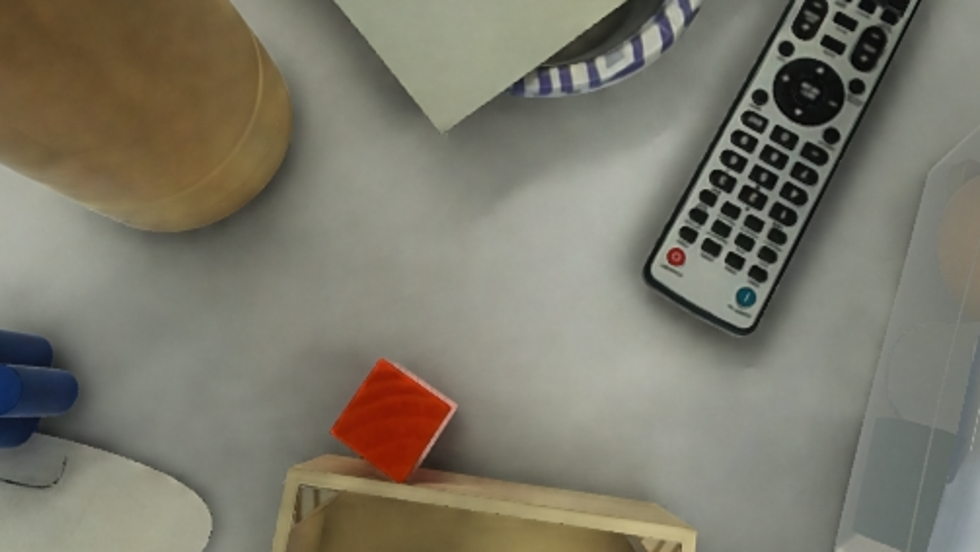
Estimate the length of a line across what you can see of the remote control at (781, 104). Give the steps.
Actual size ≈ 5.0 cm
Endpoints: (742, 84), (851, 139)
Size in the image = √((851 - 742)² + (139 - 84)²) = 122 px
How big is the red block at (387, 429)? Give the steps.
Actual size ≈ 3.1 cm
Endpoints: (366, 460), (421, 380)
Size in the image = √((421 - 366)² + (460 - 380)²) = 97 px
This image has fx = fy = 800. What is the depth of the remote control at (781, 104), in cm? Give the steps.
Depth = focal length · actual size / size in the image = 800 · 5.0 / 122 = 32.8 cm
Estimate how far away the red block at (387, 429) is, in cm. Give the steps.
Depth = focal length · actual size / size in the image = 800 · 3.1 / 97 = 25.6 cm
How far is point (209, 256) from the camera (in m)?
0.327
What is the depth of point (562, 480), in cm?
31.4
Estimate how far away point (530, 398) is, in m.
0.320
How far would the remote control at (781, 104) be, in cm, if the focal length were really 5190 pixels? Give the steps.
Depth = focal length · actual size / size in the image = 5190 · 5.0 / 122 = 212.7 cm
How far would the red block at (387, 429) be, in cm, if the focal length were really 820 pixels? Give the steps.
Depth = focal length · actual size / size in the image = 820 · 3.1 / 97 = 26.2 cm
